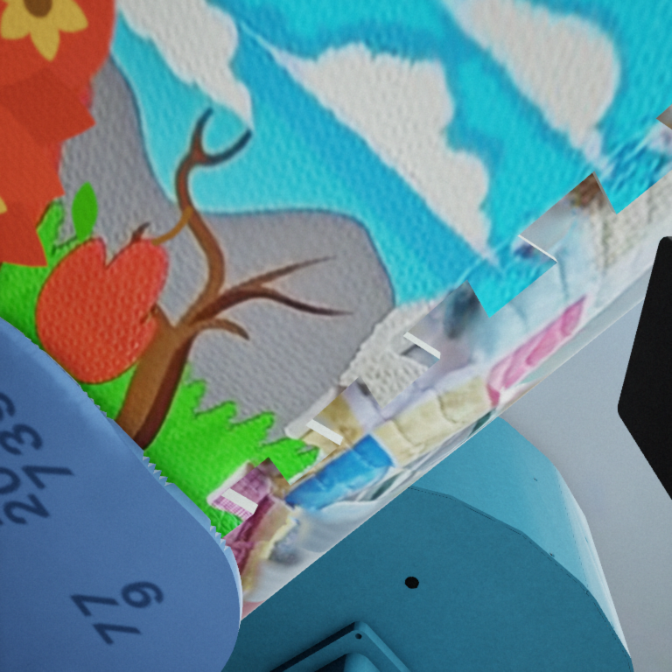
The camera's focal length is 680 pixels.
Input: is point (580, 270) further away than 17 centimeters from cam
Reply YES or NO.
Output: YES
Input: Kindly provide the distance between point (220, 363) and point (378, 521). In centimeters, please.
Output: about 34.3 centimeters
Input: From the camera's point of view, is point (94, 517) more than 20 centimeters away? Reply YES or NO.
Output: YES
